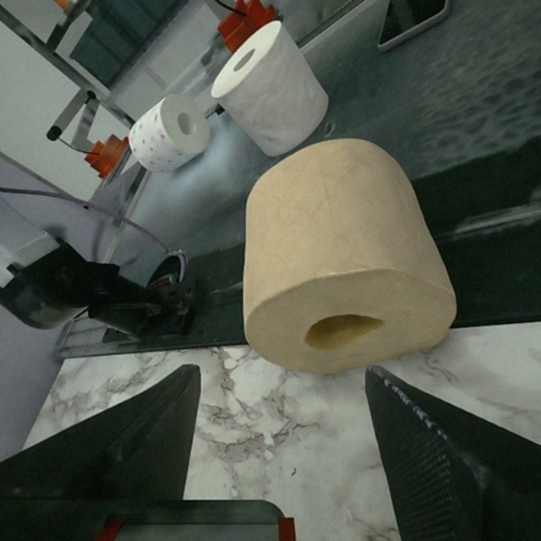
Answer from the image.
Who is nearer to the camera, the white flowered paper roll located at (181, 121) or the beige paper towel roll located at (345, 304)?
The beige paper towel roll is in front.
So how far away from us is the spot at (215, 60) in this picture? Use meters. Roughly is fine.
Approximately 1.61 m.
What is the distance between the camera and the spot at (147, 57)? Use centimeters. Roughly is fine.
Roughly 154 cm from the viewpoint.
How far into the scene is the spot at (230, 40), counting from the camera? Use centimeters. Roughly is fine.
I'd estimate 75 cm.
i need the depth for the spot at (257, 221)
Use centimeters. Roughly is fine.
Depth: 20 cm.
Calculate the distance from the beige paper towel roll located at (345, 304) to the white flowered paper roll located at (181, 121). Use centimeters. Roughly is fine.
The distance is about 59 cm.
